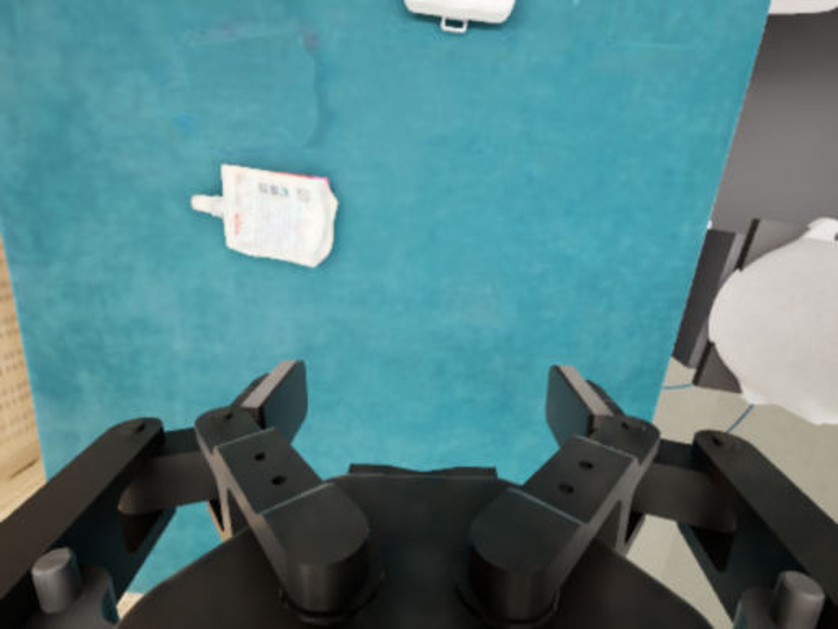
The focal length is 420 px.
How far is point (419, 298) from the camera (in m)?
0.433
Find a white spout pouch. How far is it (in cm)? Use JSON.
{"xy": [283, 212], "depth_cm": 38.8}
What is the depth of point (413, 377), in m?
0.458
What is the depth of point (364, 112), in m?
0.385
